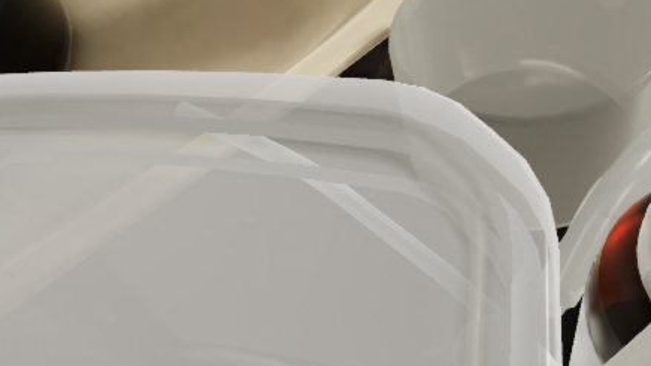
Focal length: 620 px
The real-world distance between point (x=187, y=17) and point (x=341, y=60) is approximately 3.1 inches.
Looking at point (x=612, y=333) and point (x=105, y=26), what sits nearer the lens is point (x=612, y=333).
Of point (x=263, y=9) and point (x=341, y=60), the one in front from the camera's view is point (x=341, y=60).
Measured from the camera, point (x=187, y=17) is 7.4 inches away.
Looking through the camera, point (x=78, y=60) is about 7.4 inches away.
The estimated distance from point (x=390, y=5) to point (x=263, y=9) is 2.1 inches.
